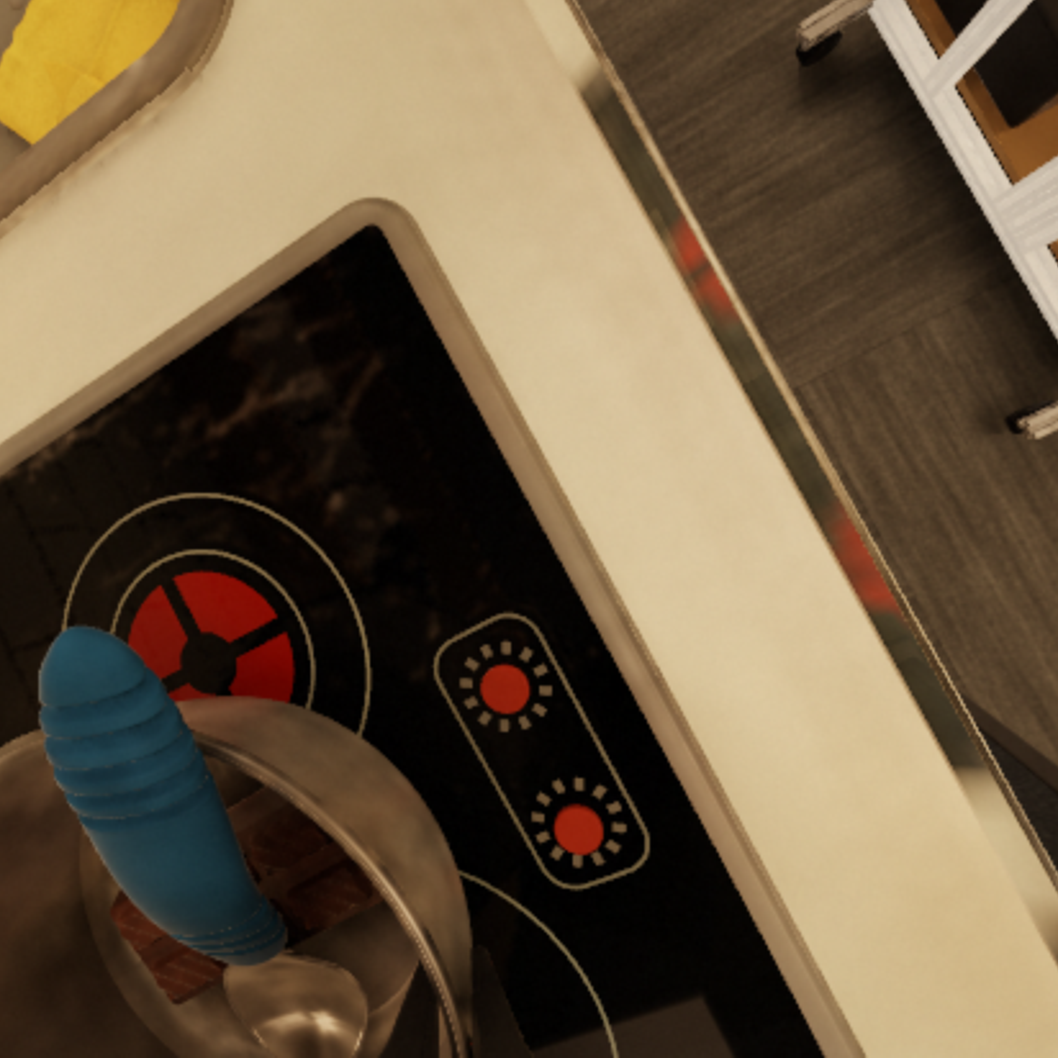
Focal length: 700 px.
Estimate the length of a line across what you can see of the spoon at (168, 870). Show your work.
True size ≈ 2.1 cm
Opposite edges: (128, 897), (233, 828)
Apparent size = √((233 - 128)² + (897 - 828)²) = 126 px
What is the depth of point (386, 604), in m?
0.174
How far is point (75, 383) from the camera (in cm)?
19.4
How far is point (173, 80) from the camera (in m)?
0.178
